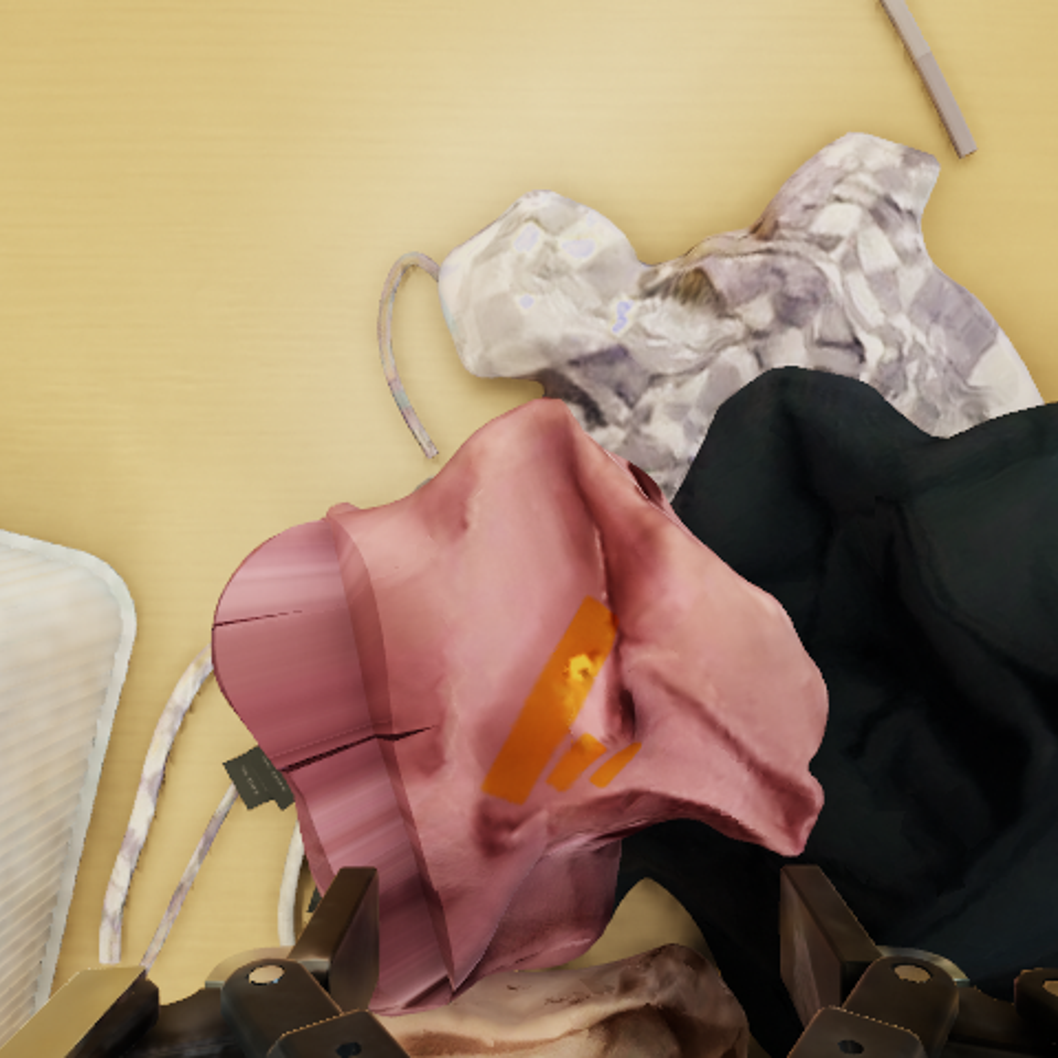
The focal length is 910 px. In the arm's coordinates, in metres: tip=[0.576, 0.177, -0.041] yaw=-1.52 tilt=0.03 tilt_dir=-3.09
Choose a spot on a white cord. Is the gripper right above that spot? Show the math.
White cord: pixel (285, 900)
Spot straight below the gripper: (571, 823)
Offset right in the image ≈ -0.097 m
Offset up in the image ≈ -0.062 m
Image right, in the arm's axes = (cos(yaw), sin(yaw)) = (cos(-1.52), sin(-1.52)) = (0.051, -0.999)
Image up, in the arm's axes = (-sin(yaw), cos(yaw)) = (0.999, 0.051)
Move = offset right × image right + offset up × image up = -0.097 × (0.051, -0.999) + (-0.062) × (0.999, 0.051) = (-0.067, 0.094) m
Target = tip + move = (0.576, 0.177) + (-0.067, 0.094) = (0.509, 0.271) m
Length of the move = √((-0.067)² + 0.094²) = 0.115 m
Lined up (within 0.02 m)? 0.115 ≥ 0.02, so no
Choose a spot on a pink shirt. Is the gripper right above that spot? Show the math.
Pink shirt: pixel (512, 759)
Spot straight below the gripper: (571, 823)
Offset right in the image ≈ -0.014 m
Offset up in the image ≈ 0.018 m
Image right, in the arm's axes = (cos(yaw), sin(yaw)) = (cos(-1.52), sin(-1.52)) = (0.051, -0.999)
Image up, in the arm's axes = (-sin(yaw), cos(yaw)) = (0.999, 0.051)
Move = offset right × image right + offset up × image up = -0.014 × (0.051, -0.999) + 0.018 × (0.999, 0.051) = (0.017, 0.015) m
Target = tip + move = (0.576, 0.177) + (0.017, 0.015) = (0.593, 0.192) m
Length of the move = √(0.017² + 0.015²) = 0.023 m
Lined up (within 0.02 m)? 0.023 ≥ 0.02, so no
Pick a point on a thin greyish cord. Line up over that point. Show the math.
Thin greyish cord: pixel (955, 135)
Spot straight below the gripper: (571, 823)
Offset right in the image ≈ 0.133 m
Offset up in the image ≈ 0.202 m
Image right, in the arm's axes = (cos(yaw), sin(yaw)) = (cos(-1.52), sin(-1.52)) = (0.051, -0.999)
Image up, in the arm's axes = (-sin(yaw), cos(yaw)) = (0.999, 0.051)
Move = offset right × image right + offset up × image up = 0.133 × (0.051, -0.999) + 0.202 × (0.999, 0.051) = (0.209, -0.123) m
Target = tip + move = (0.576, 0.177) + (0.209, -0.123) = (0.785, 0.054) m
Length of the move = √(0.209² + (-0.123)²) = 0.243 m
Lined up to begin with (within 0.02 m)? 0.243 ≥ 0.02, so no
